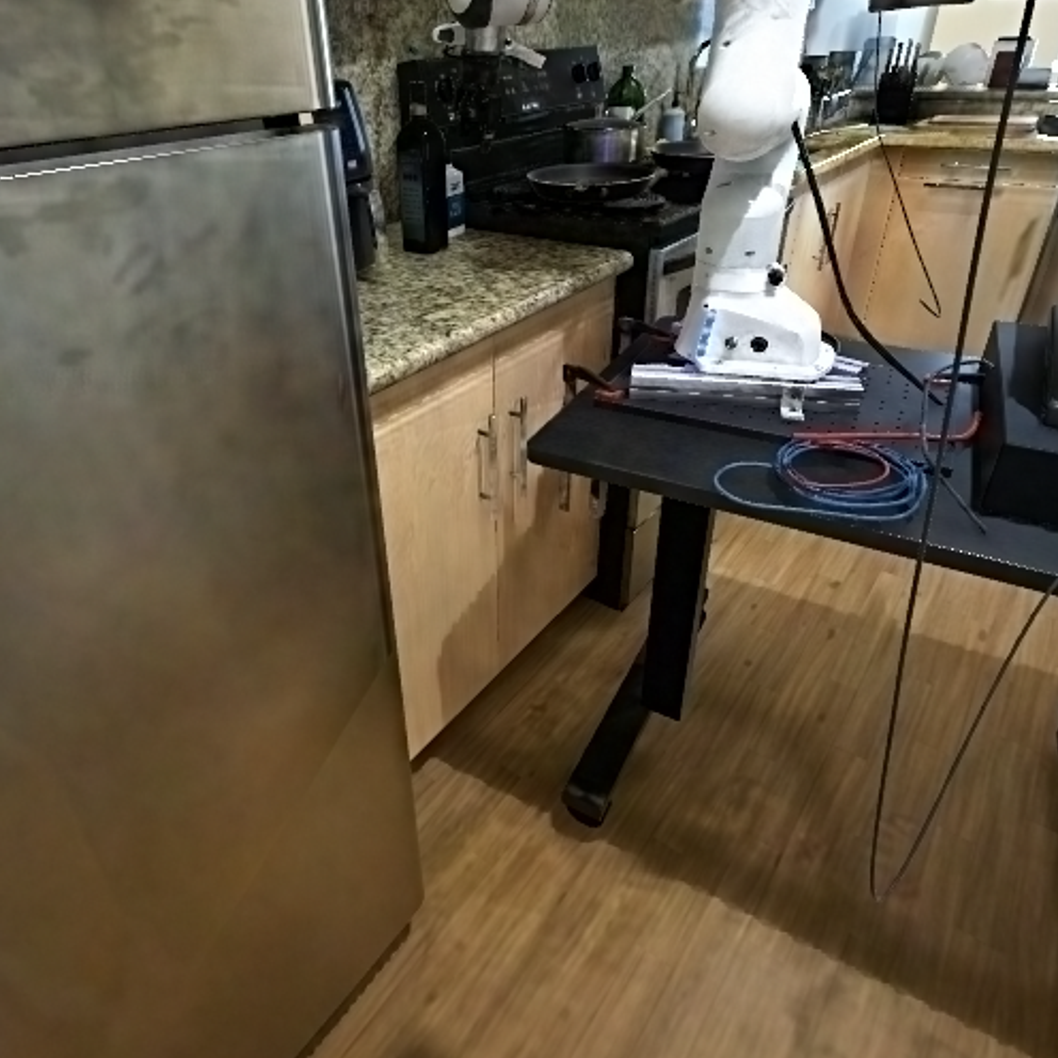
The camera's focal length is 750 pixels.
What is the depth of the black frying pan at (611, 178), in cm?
155.7
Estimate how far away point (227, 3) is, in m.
0.54
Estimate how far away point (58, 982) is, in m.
0.67
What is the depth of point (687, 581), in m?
1.30
